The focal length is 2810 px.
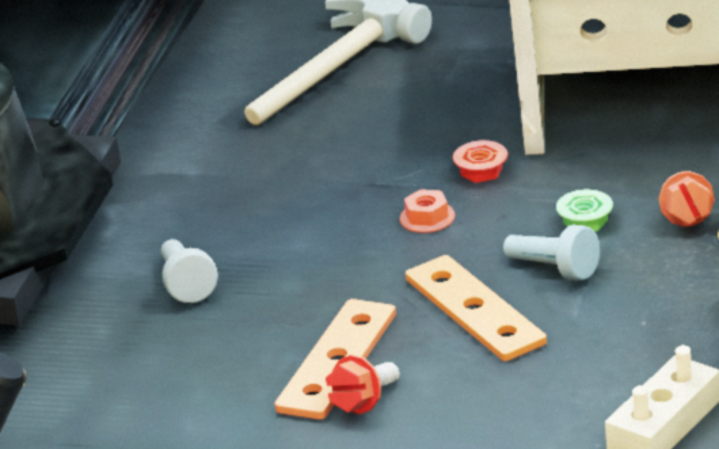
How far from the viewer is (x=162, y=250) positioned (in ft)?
5.67

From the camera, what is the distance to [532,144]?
1791 mm

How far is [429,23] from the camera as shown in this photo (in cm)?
193.4

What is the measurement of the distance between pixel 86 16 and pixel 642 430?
671 mm

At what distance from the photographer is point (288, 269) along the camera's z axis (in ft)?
5.63

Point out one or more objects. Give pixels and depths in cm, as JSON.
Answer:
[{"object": "wooden strip", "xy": [316, 364], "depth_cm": 161.7}, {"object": "screw", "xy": [362, 387], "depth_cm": 156.8}, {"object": "grey nail", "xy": [578, 262], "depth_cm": 165.9}, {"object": "toy hammer", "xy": [394, 15], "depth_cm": 192.6}, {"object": "fastener", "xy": [186, 277], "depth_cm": 168.2}]

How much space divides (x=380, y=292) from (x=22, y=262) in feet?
0.71

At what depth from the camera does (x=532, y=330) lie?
162.4cm

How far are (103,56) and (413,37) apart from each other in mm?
214

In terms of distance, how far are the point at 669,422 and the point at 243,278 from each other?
31.6 centimetres

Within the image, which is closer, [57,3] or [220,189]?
[220,189]

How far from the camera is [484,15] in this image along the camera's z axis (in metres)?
1.96

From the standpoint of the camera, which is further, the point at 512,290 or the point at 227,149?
the point at 227,149

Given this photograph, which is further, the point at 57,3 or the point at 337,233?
the point at 57,3

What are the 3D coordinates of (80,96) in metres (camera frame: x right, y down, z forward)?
(-0.188, -0.086, 1.895)

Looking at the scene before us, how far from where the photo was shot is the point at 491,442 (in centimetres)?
154.9

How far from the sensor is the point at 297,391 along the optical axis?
159.6 cm

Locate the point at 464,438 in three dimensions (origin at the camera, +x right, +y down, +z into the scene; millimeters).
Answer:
(58, 119, 1554)
